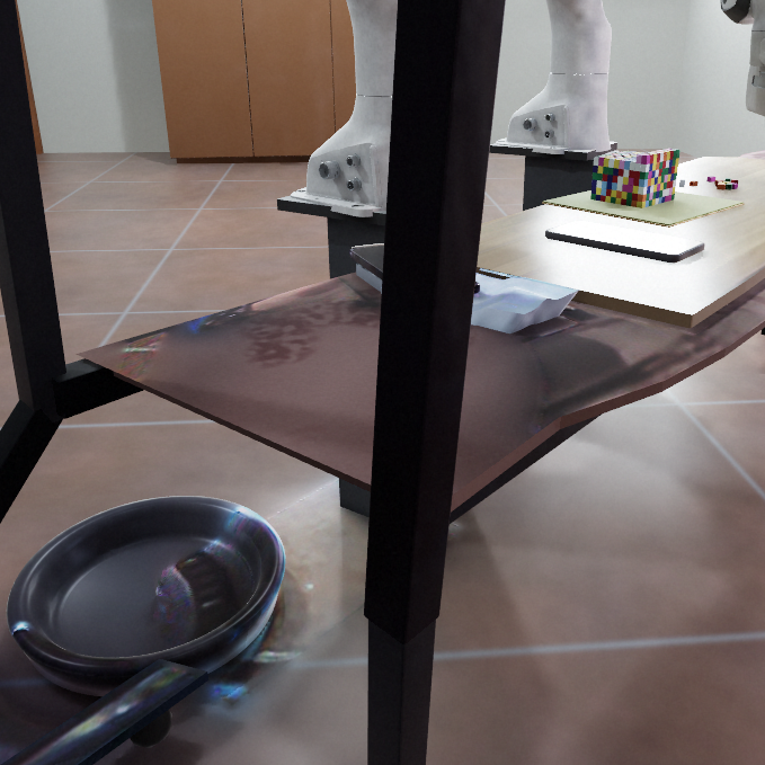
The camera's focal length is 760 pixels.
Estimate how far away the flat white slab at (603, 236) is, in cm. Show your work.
Real size ~ 16.2 cm
Edge pixels: (551, 228), (696, 253)
Apparent size = sqrt((696 - 551)**2 + (253 - 228)**2) = 147 px
Distance = focal length * real size / apparent size = 760 * 16.2 / 147 = 83.8 cm
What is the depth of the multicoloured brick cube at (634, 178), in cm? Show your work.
Real size ~ 11.2 cm
Edge pixels: (592, 178), (676, 178)
Apparent size = 676 - 592 = 84 px
Distance = focal length * real size / apparent size = 760 * 11.2 / 84 = 101.3 cm
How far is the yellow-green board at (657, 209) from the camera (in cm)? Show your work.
Real size ~ 20.7 cm
Edge pixels: (564, 208), (726, 210)
Apparent size = sqrt((726 - 564)**2 + (210 - 208)**2) = 162 px
Distance = focal length * real size / apparent size = 760 * 20.7 / 162 = 97.1 cm
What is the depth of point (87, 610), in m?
0.951
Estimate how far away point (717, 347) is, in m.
0.596
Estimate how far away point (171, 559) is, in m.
1.042
